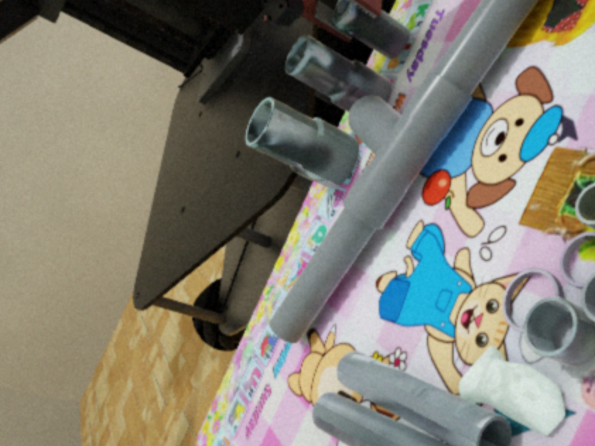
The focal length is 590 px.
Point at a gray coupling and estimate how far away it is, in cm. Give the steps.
Location: (378, 30)
Endpoints: (336, 4), (405, 46)
Span in the image = √((405 − 336)² + (46 − 4)²) = 81 px
Real span ≈ 7.2 cm
Depth = focal length × real span / span in the image = 590 × 7.2 / 81 = 52.4 cm
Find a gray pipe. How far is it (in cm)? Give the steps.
Location: (499, 24)
Endpoints: (480, 2), (517, 28)
Span in the image = √((517 − 480)² + (28 − 2)²) = 45 px
Real span ≈ 3.1 cm
Depth = focal length × real span / span in the image = 590 × 3.1 / 45 = 40.6 cm
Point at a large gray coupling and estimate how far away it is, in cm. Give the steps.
Location: (338, 85)
Endpoints: (327, 95), (349, 59)
Span in the image = √((349 − 327)² + (95 − 59)²) = 42 px
Real span ≈ 3.7 cm
Depth = focal length × real span / span in the image = 590 × 3.7 / 42 = 52.0 cm
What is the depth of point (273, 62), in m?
0.876
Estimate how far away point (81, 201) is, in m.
2.038
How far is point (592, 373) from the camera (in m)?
0.288
